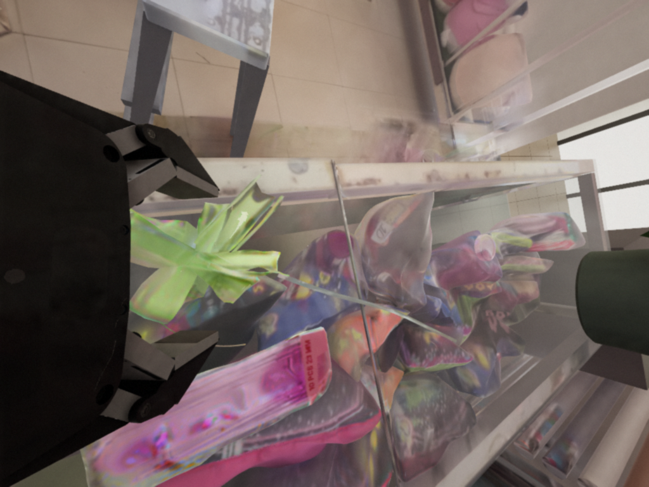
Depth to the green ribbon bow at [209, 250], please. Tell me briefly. I'd say 15.0 cm.
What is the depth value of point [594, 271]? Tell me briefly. 46.9 cm.
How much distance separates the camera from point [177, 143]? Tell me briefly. It's roughly 11.1 cm from the lens.
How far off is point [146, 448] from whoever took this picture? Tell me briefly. 14.8 cm.
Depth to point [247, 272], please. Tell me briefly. Looks like 15.7 cm.
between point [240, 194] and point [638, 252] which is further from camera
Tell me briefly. Point [638, 252] is deeper.
